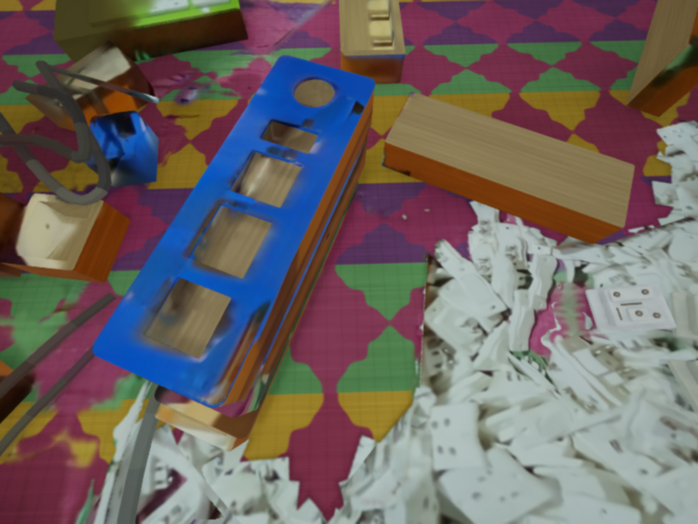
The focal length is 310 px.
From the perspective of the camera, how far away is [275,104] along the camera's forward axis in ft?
0.728

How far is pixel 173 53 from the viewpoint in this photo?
0.417 metres

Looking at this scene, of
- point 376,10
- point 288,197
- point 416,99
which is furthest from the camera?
point 376,10

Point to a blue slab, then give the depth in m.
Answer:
(115,347), 0.164 m

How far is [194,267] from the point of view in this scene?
179mm

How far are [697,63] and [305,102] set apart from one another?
1.340 ft

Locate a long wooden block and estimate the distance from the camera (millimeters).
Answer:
(546, 184), 299 millimeters

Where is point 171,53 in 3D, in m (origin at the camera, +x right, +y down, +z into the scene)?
(-0.240, -0.282, 0.416)

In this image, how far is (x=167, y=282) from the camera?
0.176 m

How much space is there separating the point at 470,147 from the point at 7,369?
479 millimetres

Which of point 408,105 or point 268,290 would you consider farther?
point 408,105

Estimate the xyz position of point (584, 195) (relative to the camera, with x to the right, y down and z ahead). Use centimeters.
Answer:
(22.6, -6.4, 29.4)

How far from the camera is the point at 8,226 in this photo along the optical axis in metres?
0.302

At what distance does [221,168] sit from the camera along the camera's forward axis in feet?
0.666

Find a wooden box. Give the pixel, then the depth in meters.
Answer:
(72,244), 0.314 meters

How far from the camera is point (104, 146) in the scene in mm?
307

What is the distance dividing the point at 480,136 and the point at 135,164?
357 mm

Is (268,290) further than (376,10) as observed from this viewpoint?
No

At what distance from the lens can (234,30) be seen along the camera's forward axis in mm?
412

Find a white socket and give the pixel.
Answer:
(625, 299)
